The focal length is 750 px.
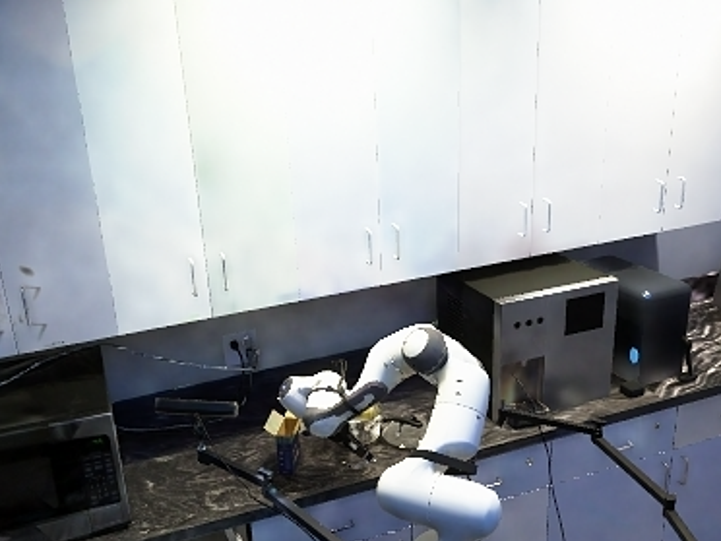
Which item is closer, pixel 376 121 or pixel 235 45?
pixel 235 45

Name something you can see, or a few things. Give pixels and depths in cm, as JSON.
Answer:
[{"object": "cupboard door", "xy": [249, 202], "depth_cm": 203.4}]

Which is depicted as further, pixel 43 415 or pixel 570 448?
pixel 570 448

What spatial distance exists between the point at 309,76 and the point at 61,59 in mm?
631

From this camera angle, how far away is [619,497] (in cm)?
254.9

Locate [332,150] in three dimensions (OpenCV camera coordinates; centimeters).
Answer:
(-8.1, -33.3, 209.0)

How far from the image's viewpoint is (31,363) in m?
2.101

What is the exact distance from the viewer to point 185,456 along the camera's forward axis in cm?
223.7

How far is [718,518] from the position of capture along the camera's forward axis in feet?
9.146

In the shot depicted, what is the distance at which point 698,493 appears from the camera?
8.868 feet

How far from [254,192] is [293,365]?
0.773 metres

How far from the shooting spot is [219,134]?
76.79 inches

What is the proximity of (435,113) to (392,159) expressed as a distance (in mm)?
181

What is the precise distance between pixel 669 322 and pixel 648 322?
8.7 centimetres

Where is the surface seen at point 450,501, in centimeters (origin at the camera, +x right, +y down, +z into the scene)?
(17.4, 45.2, 146.9)

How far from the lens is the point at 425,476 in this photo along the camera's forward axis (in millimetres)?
1515

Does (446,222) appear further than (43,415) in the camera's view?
Yes

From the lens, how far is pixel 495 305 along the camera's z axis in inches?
88.40
